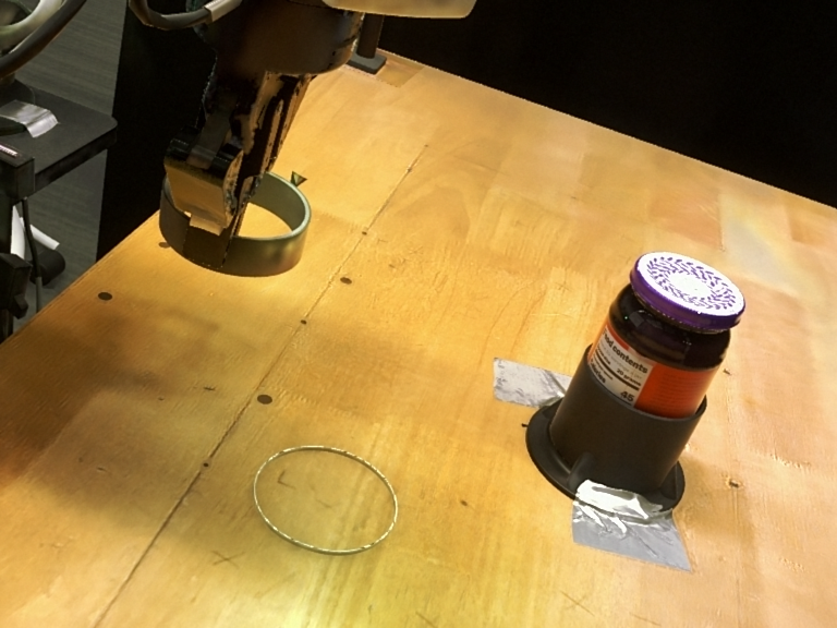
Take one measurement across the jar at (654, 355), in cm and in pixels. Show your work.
True size ≈ 7.0 cm
Opposite edges: (599, 330), (711, 382)
Apparent size = √((711 - 599)² + (382 - 330)²) = 123 px
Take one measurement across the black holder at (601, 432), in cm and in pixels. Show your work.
True size ≈ 9.5 cm
Opposite edges: (545, 405), (680, 465)
Apparent size = √((680 - 545)² + (465 - 405)²) = 148 px
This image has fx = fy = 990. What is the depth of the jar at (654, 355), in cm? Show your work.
Depth = focal length · true size / apparent size = 990 · 7.0 / 123 = 56.3 cm
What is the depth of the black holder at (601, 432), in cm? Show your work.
Depth = focal length · true size / apparent size = 990 · 9.5 / 148 = 63.5 cm
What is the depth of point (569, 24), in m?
1.143
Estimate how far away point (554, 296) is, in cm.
79.1
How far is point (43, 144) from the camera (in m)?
0.806
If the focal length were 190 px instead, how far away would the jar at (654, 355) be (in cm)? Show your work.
Depth = focal length · true size / apparent size = 190 · 7.0 / 123 = 10.8 cm
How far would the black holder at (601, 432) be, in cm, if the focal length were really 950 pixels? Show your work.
Depth = focal length · true size / apparent size = 950 · 9.5 / 148 = 61.0 cm
